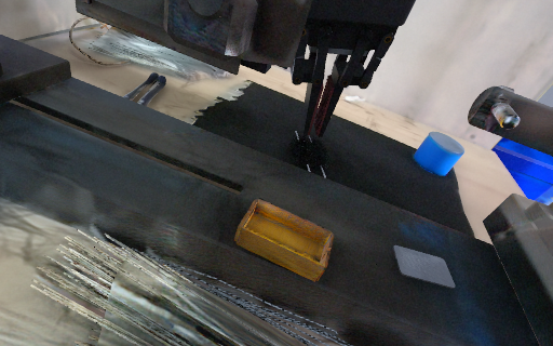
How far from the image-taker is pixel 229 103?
0.381 meters

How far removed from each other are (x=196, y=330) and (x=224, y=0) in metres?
0.152

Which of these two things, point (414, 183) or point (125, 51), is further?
point (125, 51)

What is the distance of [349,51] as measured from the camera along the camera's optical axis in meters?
0.262

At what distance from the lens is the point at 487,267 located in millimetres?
216

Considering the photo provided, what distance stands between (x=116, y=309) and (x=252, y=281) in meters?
0.072

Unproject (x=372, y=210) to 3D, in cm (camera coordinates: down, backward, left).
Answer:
(2.9, -22.8, -7.4)

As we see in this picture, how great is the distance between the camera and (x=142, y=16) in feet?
0.454

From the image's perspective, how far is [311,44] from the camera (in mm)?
255

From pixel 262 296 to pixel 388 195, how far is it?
0.198 meters

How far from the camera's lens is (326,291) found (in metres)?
0.164

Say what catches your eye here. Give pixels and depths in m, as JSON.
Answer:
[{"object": "short blue cylinder", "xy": [439, 149], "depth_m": 0.375}, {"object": "flat grey metal plate", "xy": [435, 266], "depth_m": 0.197}, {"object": "small yellow trough", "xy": [296, 233], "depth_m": 0.183}, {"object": "finished brush", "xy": [321, 155], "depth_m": 0.318}, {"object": "spindle", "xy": [483, 115], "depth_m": 0.141}]

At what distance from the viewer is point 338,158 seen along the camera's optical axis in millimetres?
353

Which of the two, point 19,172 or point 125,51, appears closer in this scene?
point 19,172

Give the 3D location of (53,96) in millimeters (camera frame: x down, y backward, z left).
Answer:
(-58, -224, 169)

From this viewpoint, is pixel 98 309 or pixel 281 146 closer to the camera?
pixel 98 309

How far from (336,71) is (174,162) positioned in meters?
0.179

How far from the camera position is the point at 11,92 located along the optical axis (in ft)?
0.663
